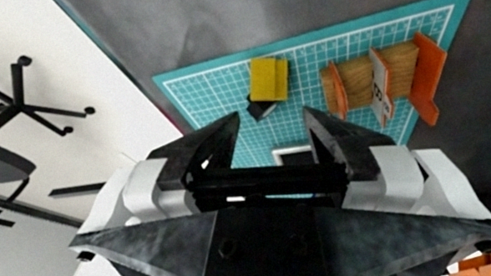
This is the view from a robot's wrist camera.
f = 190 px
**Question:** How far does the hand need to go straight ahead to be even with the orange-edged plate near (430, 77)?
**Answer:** 16 mm

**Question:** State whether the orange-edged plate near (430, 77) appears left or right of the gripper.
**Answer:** Right

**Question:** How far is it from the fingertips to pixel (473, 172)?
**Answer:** 442 mm

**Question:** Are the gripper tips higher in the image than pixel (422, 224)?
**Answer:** Yep

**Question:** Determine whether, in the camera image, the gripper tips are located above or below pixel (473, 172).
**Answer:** Above

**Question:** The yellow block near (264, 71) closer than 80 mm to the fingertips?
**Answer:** Yep

